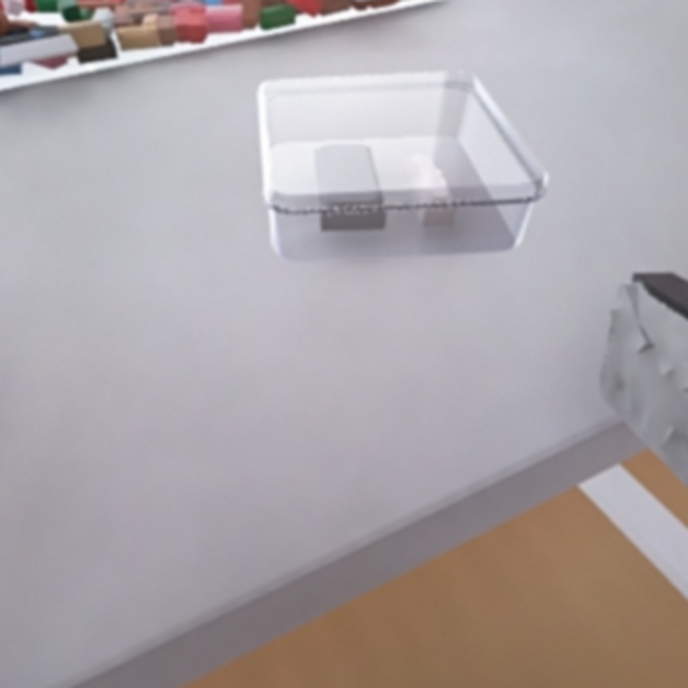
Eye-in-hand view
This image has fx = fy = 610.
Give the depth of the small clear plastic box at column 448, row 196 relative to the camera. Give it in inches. about 4.6 in
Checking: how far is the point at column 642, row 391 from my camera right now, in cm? about 6.9 cm
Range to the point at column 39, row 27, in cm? about 19.9 cm
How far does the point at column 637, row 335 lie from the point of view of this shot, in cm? about 6.9 cm
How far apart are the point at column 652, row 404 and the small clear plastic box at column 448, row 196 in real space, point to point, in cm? about 6.1 cm
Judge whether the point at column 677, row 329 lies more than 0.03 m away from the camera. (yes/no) yes
